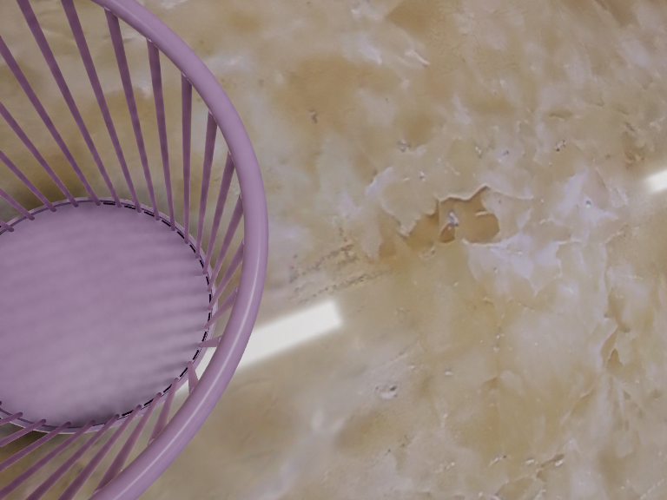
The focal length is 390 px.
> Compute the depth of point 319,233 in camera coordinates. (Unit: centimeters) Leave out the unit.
16.5
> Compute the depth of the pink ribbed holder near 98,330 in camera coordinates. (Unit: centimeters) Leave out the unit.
12.7
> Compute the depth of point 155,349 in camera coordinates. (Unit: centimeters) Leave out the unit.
13.1
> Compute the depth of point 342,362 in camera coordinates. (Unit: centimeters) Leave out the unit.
15.5
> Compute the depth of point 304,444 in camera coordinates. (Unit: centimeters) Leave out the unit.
14.3
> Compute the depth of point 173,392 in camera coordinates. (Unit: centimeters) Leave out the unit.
8.9
